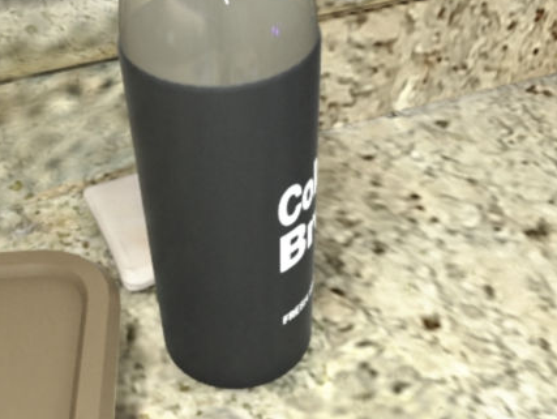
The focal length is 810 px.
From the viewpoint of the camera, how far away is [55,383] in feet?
0.957

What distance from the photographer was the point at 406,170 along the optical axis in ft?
1.576

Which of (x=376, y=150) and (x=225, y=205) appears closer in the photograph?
(x=225, y=205)

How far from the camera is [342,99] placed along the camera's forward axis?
0.499 meters

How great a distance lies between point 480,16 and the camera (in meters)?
0.498

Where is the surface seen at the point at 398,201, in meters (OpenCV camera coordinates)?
(0.068, -0.004, 0.460)

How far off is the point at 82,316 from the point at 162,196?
0.193ft

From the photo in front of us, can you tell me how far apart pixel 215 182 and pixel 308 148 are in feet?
0.122

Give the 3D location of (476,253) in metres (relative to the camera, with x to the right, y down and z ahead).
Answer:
(0.105, 0.023, 0.429)

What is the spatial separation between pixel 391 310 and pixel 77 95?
19.7 centimetres

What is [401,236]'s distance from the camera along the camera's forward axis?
1.440 ft

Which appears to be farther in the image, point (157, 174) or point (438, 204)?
point (438, 204)

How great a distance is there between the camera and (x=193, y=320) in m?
0.337

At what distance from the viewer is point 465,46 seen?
20.04 inches

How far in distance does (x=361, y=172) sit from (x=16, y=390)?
25.2 cm

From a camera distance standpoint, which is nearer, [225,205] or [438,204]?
[225,205]

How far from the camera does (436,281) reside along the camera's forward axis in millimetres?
415
